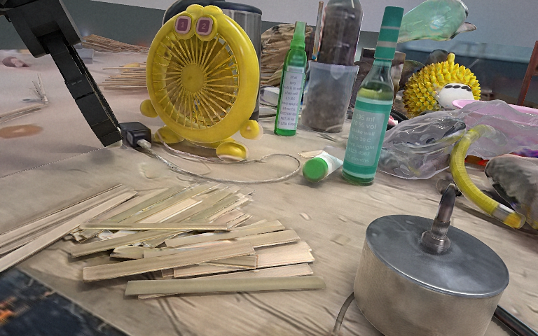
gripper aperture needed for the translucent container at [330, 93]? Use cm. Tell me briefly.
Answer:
The translucent container at [330, 93] is roughly 9.9 cm across.
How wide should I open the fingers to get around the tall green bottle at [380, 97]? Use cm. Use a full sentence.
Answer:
To grasp the tall green bottle at [380, 97], the gripper must open about 4.9 cm.
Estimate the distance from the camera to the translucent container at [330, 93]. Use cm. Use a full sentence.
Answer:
From the viewpoint of this photo, the translucent container at [330, 93] is 70.7 cm away.
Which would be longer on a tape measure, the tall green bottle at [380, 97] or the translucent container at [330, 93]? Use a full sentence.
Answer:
Of the tall green bottle at [380, 97] and the translucent container at [330, 93], the one you would call bigger is the tall green bottle.
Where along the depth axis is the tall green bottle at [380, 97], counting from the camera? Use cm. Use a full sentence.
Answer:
The tall green bottle at [380, 97] lies at roughly 45.8 cm from the camera.
